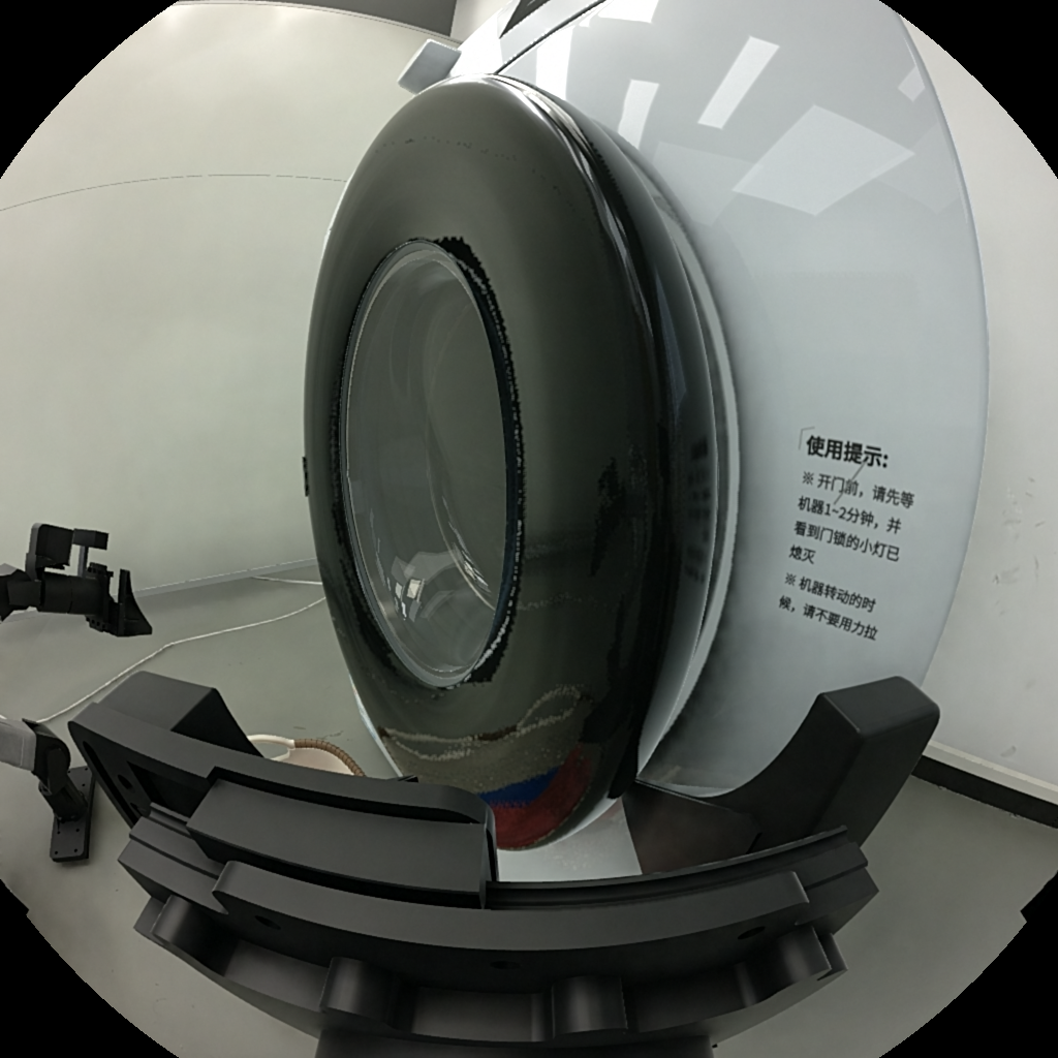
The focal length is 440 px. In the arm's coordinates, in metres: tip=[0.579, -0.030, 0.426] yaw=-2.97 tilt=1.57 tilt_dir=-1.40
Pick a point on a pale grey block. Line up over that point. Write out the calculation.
Pale grey block: at (438, 64)
Where the gripper would land: (516, 1004)
Gap right in the image ≈ -0.072 m
Gap up in the image ≈ 0.167 m
Image right, in the arm's axes = (cos(yaw), sin(yaw)) = (cos(-2.97), sin(-2.97)) = (-0.985, -0.171)
Image up, in the arm's axes = (-sin(yaw), cos(yaw)) = (0.171, -0.985)
Move = gap right × image right + gap up × image up = -0.072 × (-0.985, -0.171) + 0.167 × (0.171, -0.985) = (0.099, -0.152) m
Goal = tip + move = (0.579, -0.030) + (0.099, -0.152) = (0.678, -0.182) m
Length of the move = √(0.099² + (-0.152)²) = 0.181 m
Lined up already (within 0.02 m)? 0.181 ≥ 0.02, so no
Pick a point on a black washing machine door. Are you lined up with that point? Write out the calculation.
Black washing machine door: at (532, 254)
Where the gripper would land: (516, 1004)
Gap right in the image ≈ 0.000 m
Gap up in the image ≈ 0.012 m
Image right, in the arm's axes = (cos(yaw), sin(yaw)) = (cos(-2.97), sin(-2.97)) = (-0.985, -0.171)
Image up, in the arm's axes = (-sin(yaw), cos(yaw)) = (0.171, -0.985)
Move = gap right × image right + gap up × image up = 0.000 × (-0.985, -0.171) + 0.012 × (0.171, -0.985) = (0.002, -0.012) m
Goal = tip + move = (0.579, -0.030) + (0.002, -0.012) = (0.581, -0.042) m
Length of the move = √(0.002² + (-0.012)²) = 0.012 m
Lined up (within 0.02 m)? 0.012 < 0.02, so yes
